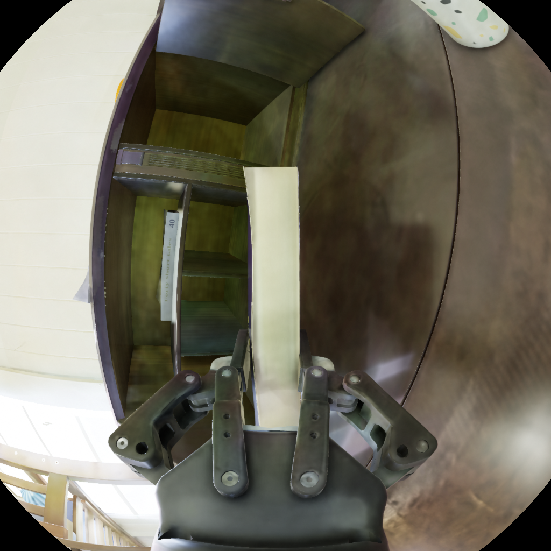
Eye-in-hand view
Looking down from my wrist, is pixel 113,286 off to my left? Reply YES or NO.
YES
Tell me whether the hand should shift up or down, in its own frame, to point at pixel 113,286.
down
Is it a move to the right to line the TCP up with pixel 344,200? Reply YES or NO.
YES
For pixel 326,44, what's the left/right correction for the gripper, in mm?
right: 66 millimetres
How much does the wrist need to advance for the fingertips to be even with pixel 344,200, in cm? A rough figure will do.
10 centimetres
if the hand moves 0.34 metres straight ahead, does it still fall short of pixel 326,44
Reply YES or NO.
NO
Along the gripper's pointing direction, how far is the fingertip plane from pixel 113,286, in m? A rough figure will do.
0.14 metres
